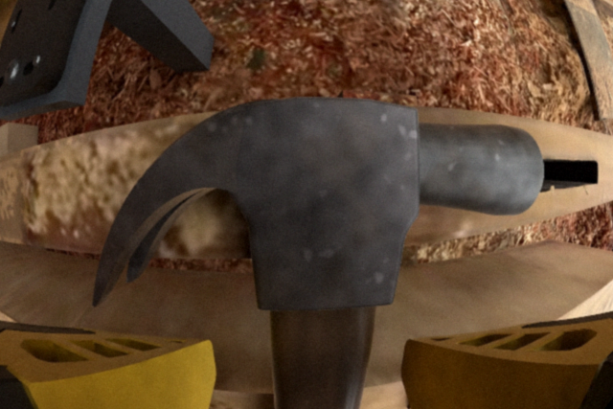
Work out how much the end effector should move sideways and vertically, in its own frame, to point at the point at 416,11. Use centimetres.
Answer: Right by 14.4 cm, up by 29.0 cm
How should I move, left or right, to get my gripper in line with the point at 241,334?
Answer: Left
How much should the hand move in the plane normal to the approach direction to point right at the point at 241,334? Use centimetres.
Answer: Left by 3.4 cm, down by 2.1 cm
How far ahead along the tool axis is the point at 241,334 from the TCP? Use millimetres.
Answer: About 61 mm
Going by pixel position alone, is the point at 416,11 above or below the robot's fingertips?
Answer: Above
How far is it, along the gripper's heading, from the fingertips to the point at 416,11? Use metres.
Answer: About 0.165 m
